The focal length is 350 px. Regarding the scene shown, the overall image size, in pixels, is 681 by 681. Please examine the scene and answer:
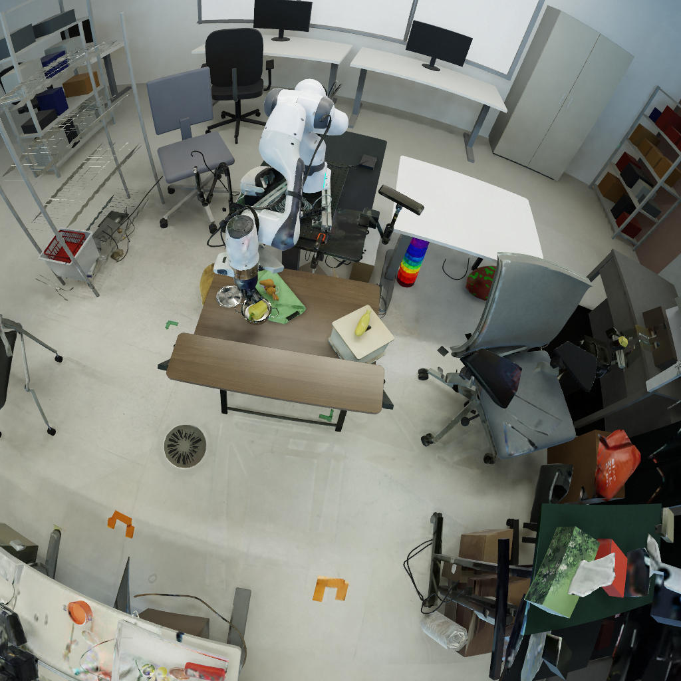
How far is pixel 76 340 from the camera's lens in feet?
5.69

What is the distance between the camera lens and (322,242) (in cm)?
138.0

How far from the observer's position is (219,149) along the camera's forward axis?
1.97 meters

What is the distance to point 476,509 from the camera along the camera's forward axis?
5.376ft

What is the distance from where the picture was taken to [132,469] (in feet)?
4.87

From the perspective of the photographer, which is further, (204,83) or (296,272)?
(204,83)

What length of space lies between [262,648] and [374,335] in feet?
5.09

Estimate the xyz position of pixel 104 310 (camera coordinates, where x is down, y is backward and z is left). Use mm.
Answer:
(-190, -1857, 1481)

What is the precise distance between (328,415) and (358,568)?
0.80 meters

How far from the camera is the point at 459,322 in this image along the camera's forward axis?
2175mm

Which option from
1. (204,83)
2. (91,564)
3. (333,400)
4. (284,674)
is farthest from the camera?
(204,83)

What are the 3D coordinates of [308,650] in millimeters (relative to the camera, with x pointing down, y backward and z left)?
(1477, -1206, 150)

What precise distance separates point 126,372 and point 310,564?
1.41 meters

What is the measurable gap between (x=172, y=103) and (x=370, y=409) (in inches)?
87.75

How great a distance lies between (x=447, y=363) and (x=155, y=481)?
1.74m

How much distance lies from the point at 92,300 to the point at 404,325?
201.6cm

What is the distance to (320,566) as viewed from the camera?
142.5 centimetres

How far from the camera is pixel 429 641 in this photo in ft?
4.19

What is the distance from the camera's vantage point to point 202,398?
172.2cm

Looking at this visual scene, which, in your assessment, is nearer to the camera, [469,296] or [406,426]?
[406,426]

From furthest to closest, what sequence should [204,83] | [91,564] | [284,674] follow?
1. [204,83]
2. [91,564]
3. [284,674]

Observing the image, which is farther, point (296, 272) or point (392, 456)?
point (392, 456)

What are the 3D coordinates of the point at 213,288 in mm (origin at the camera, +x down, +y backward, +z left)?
(-189, -1221, 464)
